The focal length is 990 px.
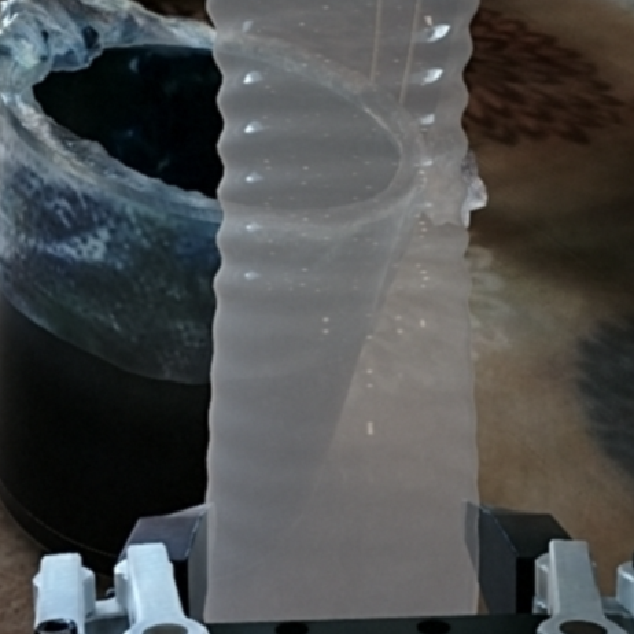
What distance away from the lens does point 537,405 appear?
0.861 meters

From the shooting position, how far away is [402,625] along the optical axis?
14.0 cm

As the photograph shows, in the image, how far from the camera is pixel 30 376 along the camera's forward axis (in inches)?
21.26

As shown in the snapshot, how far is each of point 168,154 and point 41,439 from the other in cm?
22.1

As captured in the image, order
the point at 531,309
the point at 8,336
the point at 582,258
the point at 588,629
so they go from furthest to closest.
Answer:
the point at 582,258
the point at 531,309
the point at 8,336
the point at 588,629

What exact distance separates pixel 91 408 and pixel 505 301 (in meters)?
0.559

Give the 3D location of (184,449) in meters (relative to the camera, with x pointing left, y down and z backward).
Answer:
(0.072, 0.072, -0.535)

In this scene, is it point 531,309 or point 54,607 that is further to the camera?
point 531,309

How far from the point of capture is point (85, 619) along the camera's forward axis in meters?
0.160

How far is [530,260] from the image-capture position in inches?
42.06

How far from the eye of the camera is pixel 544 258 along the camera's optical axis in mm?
1078

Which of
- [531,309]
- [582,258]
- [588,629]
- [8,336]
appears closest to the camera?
[588,629]

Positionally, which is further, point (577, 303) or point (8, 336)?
point (577, 303)

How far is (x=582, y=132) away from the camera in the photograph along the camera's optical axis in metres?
1.401

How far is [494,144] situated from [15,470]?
34.53 inches

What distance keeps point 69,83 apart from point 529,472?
45.3 cm

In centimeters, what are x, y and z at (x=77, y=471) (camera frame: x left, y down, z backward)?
(13.5, 8.7, -55.3)

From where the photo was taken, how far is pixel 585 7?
1.926 meters

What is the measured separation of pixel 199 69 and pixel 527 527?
0.505 m

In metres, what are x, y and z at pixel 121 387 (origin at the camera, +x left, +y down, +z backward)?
(0.102, 0.037, -0.512)

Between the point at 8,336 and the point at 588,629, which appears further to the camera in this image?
the point at 8,336

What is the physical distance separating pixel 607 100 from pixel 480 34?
0.810 feet

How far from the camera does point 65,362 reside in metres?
0.518
